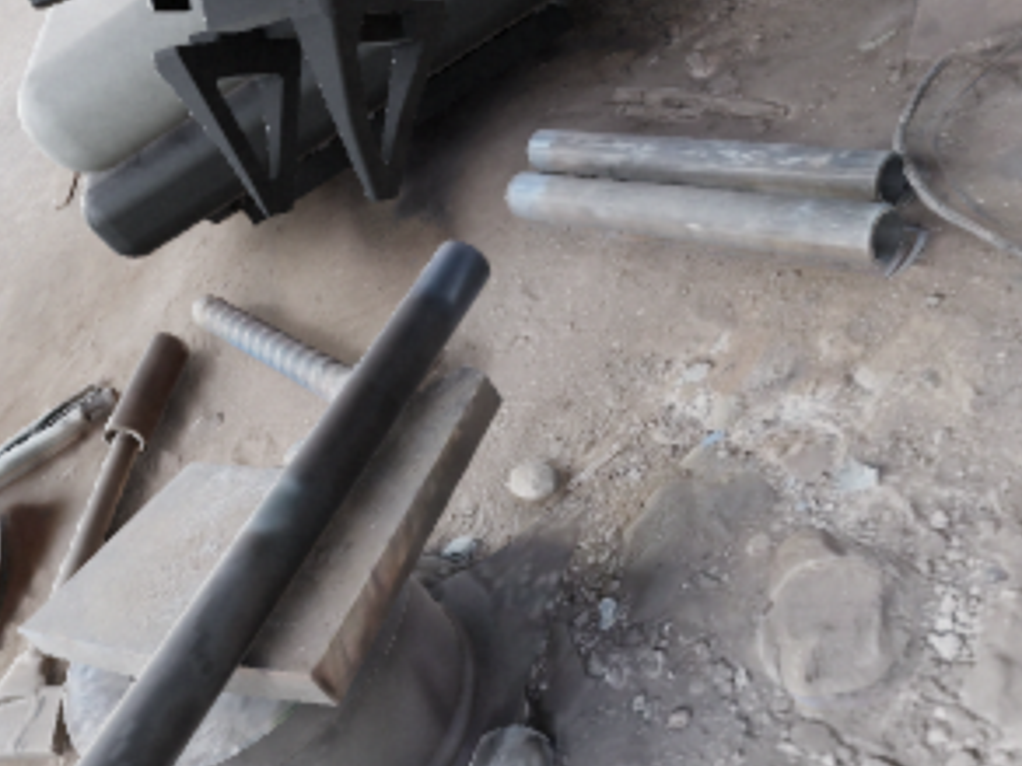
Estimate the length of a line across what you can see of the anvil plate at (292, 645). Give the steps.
True size ≈ 15.3 cm
Opposite edges: (280, 698), (487, 378)
Size in the image = sqrt((487 - 280)^2 + (698 - 378)^2) = 381 px
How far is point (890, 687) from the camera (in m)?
0.394
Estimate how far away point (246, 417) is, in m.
0.731
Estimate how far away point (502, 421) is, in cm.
58.9
